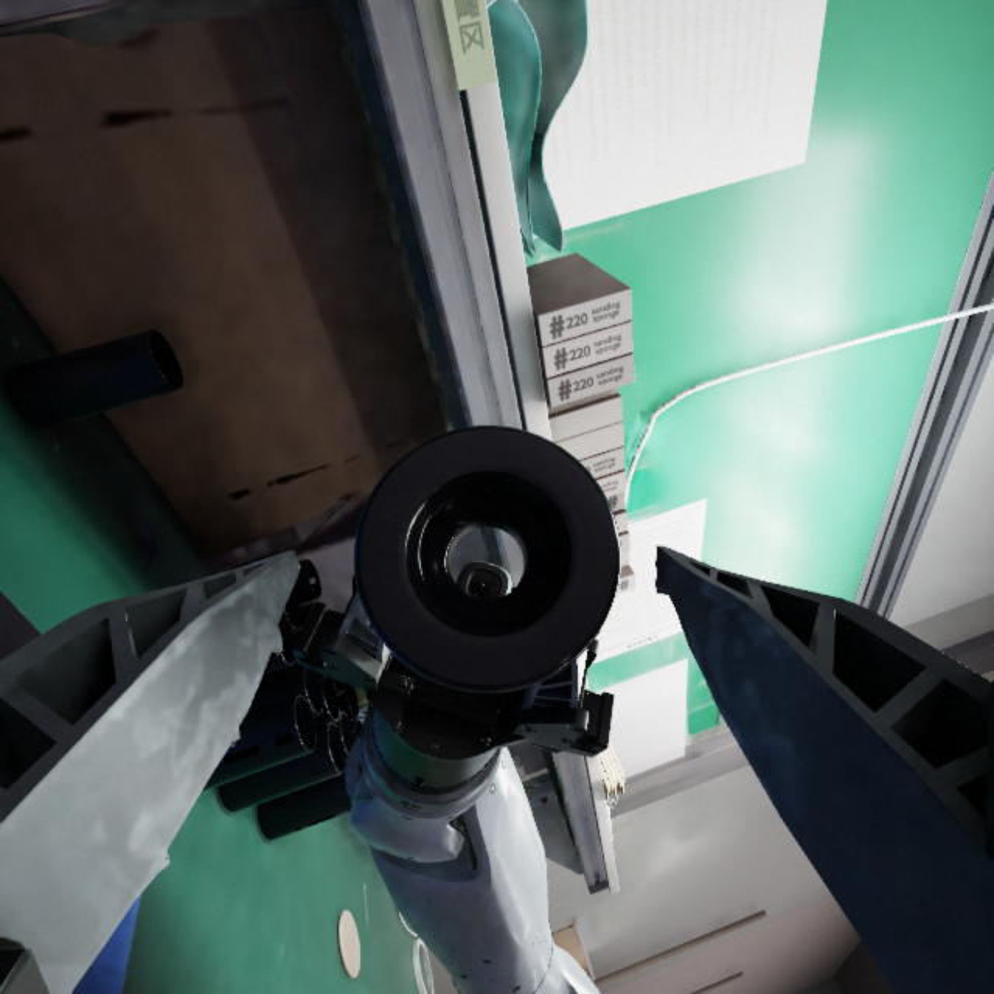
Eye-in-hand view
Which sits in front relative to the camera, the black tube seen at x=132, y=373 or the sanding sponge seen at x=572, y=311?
The sanding sponge.

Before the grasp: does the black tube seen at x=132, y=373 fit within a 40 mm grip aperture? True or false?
false

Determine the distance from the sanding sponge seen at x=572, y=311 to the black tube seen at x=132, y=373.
Roughly 0.344 m.

